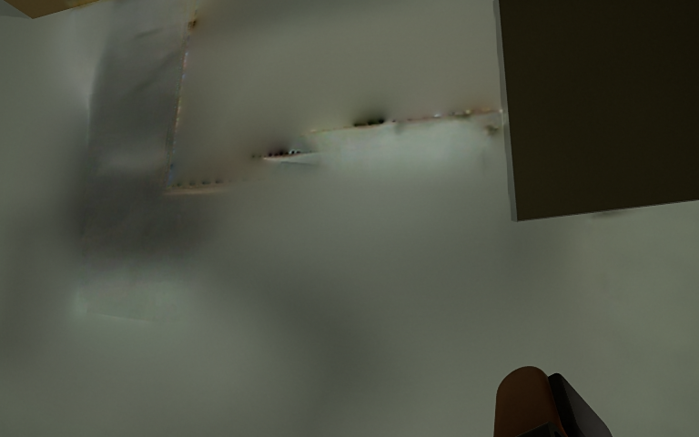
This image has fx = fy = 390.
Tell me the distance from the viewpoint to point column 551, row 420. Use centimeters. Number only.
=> 8.9
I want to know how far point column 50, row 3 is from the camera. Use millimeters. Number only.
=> 1374
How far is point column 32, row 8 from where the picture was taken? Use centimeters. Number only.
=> 140.4
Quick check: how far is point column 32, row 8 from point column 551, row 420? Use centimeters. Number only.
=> 195.6
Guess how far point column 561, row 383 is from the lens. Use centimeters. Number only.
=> 9.8
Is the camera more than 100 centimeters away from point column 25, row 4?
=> Yes
